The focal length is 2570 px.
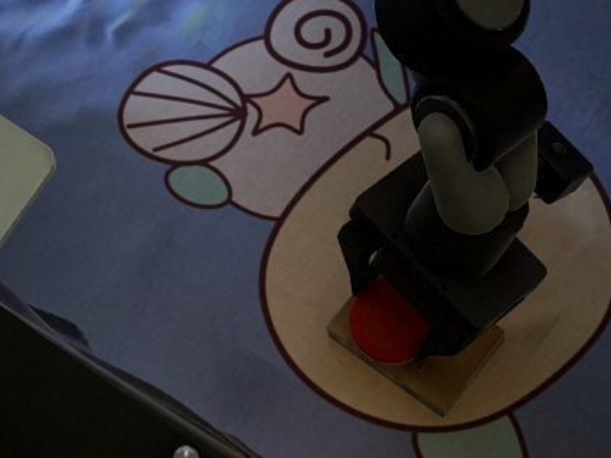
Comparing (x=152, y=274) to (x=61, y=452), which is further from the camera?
(x=152, y=274)

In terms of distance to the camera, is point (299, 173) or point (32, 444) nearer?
point (32, 444)

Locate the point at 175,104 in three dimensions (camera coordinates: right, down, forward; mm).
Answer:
(-82, -78, 1617)

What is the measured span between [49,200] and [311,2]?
208 mm

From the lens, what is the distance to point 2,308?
1.070 metres

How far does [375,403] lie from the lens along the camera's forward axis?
157.0 cm

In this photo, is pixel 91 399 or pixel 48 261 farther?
pixel 48 261

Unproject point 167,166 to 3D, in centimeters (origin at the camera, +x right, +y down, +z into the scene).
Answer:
(-8.6, -3.9, 160.8)

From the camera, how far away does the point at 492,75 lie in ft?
4.415

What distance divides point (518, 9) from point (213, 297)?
1.143ft

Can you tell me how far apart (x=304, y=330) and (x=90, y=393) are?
53.5 centimetres

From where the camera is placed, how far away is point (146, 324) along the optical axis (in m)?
1.585

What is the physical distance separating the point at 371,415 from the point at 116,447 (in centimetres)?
53.5

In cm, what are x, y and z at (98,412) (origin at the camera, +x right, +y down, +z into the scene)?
(-8.5, 7.5, 105.3)

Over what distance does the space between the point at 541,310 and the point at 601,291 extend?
0.039 meters

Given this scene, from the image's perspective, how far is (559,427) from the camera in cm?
156.3

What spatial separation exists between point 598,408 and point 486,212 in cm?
23.7

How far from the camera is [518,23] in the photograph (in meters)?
1.327

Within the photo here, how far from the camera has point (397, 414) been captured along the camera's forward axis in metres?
1.568

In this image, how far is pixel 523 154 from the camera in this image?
1.387m

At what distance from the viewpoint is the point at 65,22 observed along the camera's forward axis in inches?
64.07
